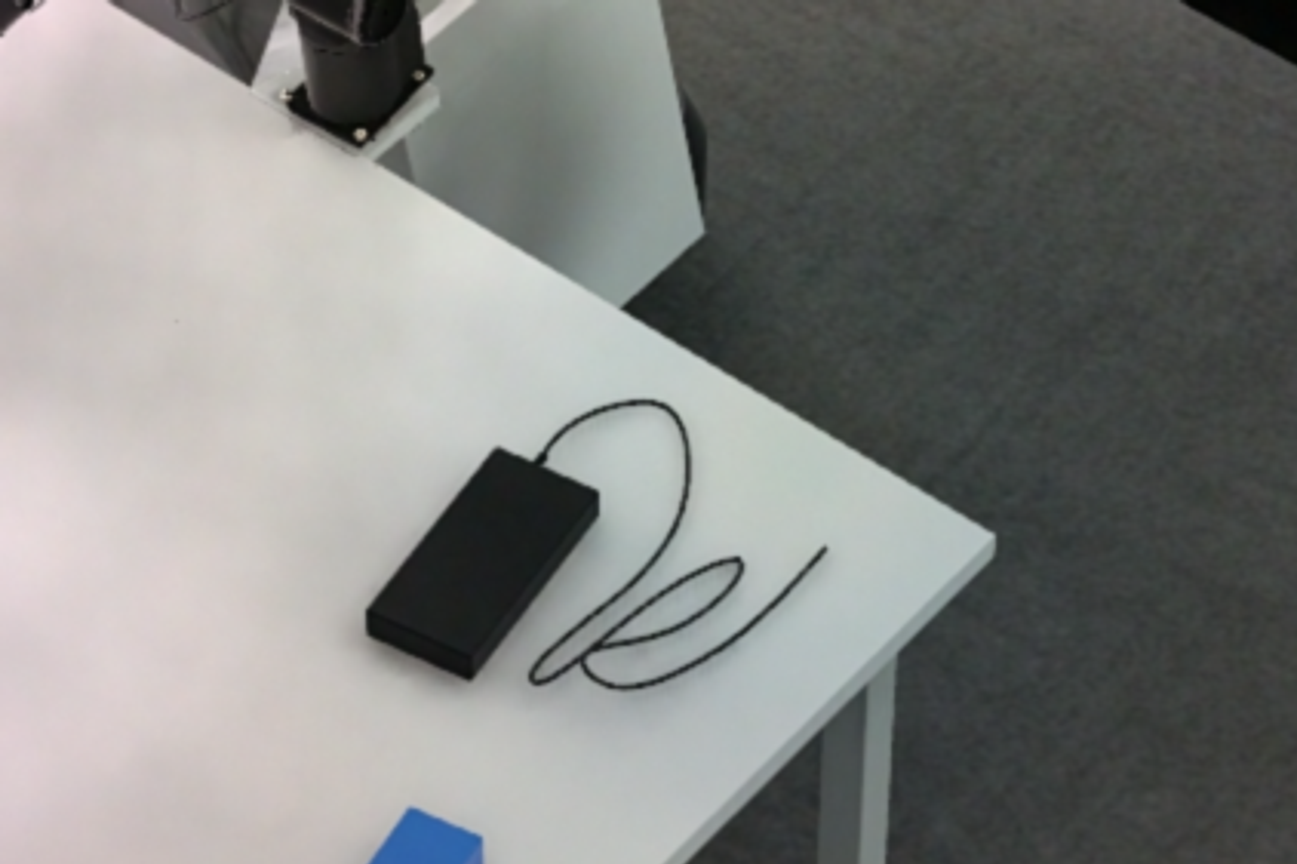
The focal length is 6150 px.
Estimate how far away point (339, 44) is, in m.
4.723
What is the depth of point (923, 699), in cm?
540.7
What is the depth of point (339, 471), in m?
4.572
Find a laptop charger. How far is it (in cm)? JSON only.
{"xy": [477, 588], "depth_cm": 446.0}
